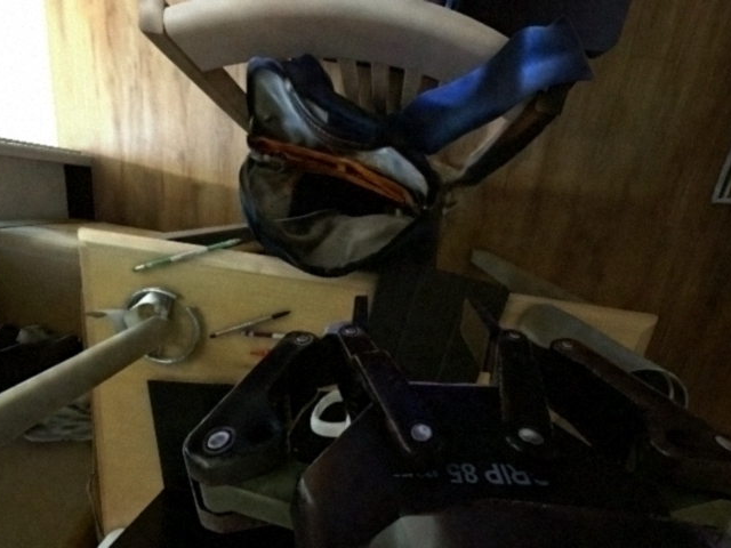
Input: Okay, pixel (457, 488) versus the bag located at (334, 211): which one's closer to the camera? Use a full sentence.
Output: Of pixel (457, 488) and the bag located at (334, 211), the camera is closer to pixel (457, 488).
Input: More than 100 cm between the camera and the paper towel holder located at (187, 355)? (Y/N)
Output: N
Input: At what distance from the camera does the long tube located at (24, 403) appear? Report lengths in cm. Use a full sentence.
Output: The long tube located at (24, 403) lies at roughly 29.6 cm from the camera.
